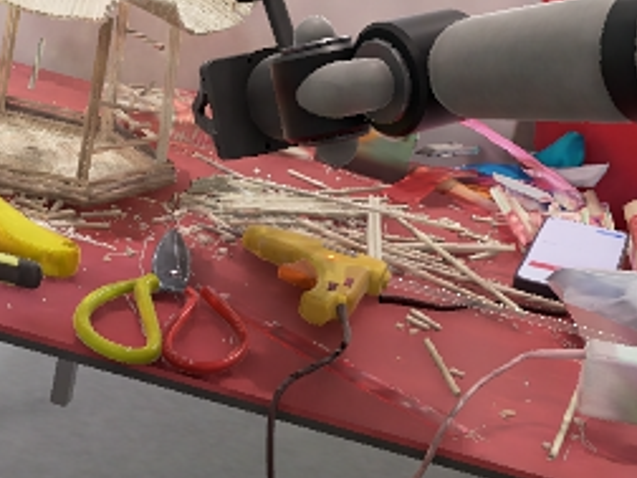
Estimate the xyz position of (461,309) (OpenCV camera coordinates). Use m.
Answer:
(0.104, 0.051, 0.908)

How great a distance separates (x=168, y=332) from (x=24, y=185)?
250 millimetres

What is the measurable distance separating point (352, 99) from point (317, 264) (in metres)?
0.226

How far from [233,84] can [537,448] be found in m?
0.294

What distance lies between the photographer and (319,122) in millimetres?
690

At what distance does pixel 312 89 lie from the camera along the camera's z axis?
681 millimetres

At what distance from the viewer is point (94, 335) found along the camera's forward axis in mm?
702

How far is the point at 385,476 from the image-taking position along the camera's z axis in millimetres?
2159

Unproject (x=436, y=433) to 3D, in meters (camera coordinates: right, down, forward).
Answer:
(0.066, 0.110, 0.705)

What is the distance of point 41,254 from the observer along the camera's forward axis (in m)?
0.781

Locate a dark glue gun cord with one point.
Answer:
(297, 375)

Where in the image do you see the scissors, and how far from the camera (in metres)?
(178, 274), 0.812 metres

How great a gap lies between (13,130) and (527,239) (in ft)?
1.462

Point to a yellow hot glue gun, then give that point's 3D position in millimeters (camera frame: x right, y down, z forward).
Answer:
[297, 261], at (-16, 16, 887)

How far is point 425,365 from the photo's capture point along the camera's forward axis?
795 millimetres

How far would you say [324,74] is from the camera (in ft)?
2.217

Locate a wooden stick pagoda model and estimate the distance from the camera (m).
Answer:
[87, 163], 0.926 m

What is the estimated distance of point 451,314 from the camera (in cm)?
89.3
